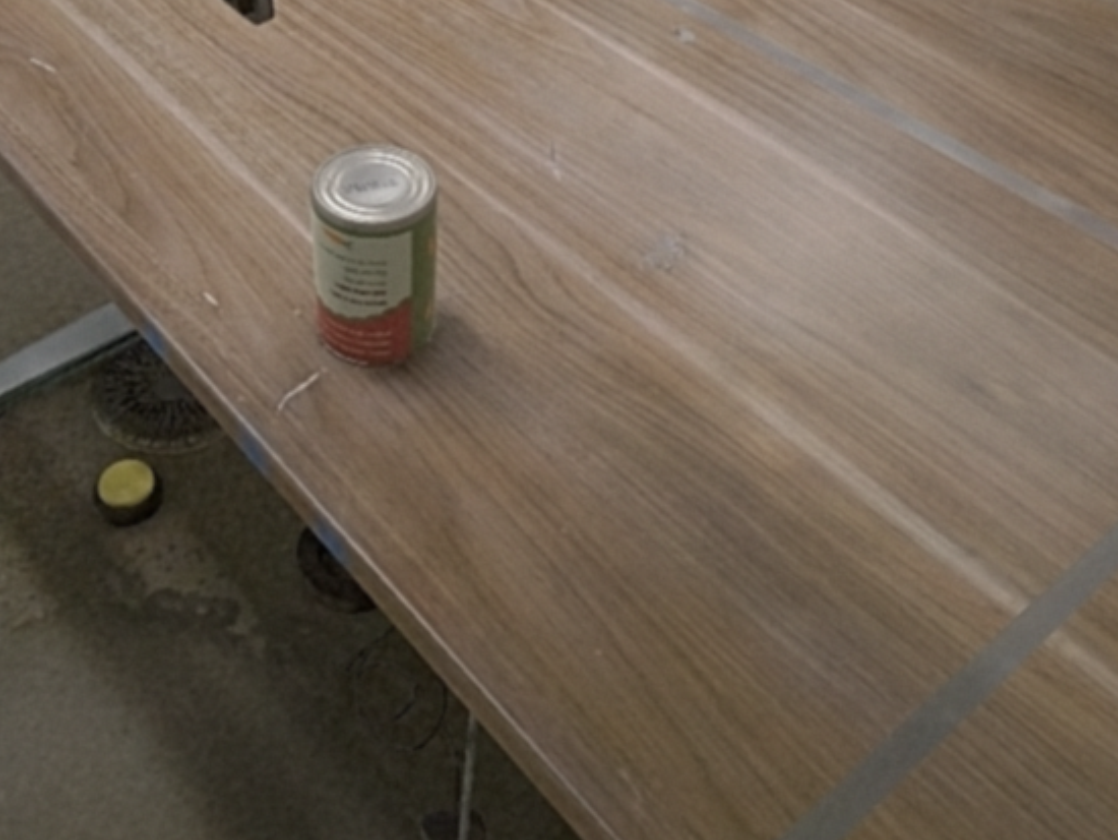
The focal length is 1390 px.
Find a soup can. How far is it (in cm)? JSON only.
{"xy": [381, 228], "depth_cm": 68.1}
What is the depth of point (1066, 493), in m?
0.674
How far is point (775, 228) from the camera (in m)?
0.824
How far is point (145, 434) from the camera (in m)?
1.821
